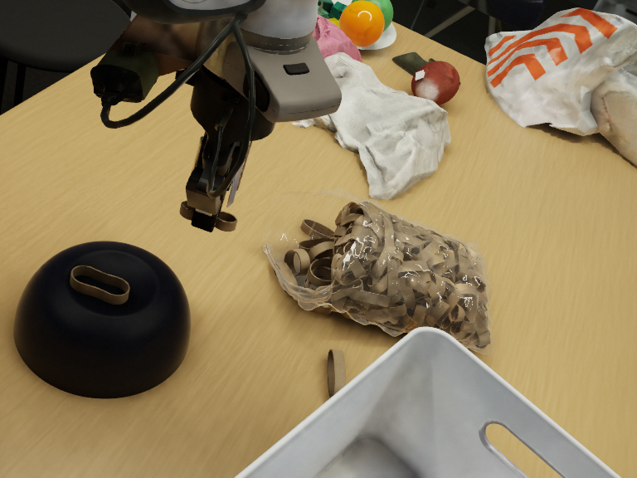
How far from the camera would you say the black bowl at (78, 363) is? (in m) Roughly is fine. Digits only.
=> 0.66
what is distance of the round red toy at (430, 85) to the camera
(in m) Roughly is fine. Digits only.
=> 1.23
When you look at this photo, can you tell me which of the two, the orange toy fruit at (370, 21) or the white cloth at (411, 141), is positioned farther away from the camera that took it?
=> orange toy fruit
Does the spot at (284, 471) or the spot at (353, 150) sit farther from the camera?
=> spot at (353, 150)
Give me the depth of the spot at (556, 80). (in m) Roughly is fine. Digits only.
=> 1.31
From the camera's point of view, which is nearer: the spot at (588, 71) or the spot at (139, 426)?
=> spot at (139, 426)
